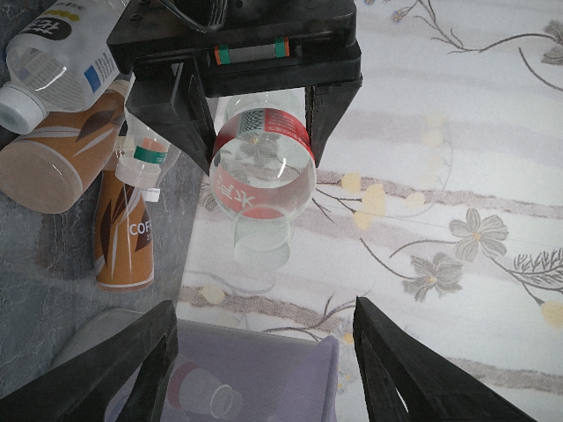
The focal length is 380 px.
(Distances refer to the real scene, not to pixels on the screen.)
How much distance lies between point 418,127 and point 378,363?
0.640 m

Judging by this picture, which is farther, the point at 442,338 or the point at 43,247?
the point at 442,338

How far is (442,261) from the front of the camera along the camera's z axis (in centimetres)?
68.4

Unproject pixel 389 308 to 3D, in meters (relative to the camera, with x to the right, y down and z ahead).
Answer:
(0.196, 0.177, 0.692)

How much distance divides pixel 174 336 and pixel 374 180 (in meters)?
0.607

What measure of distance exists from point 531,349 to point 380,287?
0.882 feet

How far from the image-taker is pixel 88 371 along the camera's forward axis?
9.6cm

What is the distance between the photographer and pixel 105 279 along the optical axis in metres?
0.400

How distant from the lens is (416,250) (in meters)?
0.692

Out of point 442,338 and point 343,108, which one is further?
point 442,338

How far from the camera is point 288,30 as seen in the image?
0.491 feet

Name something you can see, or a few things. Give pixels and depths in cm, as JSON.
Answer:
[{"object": "purple container", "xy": [315, 404], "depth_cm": 34.5}, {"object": "clear plastic bottle", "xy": [244, 160], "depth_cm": 19.4}]

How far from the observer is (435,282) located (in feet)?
2.242

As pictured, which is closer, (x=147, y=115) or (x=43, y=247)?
(x=147, y=115)

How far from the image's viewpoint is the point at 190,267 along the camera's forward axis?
0.736 meters

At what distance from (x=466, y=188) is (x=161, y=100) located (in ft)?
2.105

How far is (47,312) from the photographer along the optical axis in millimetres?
373

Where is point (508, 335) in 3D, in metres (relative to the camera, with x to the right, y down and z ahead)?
(0.393, 0.215, 0.658)
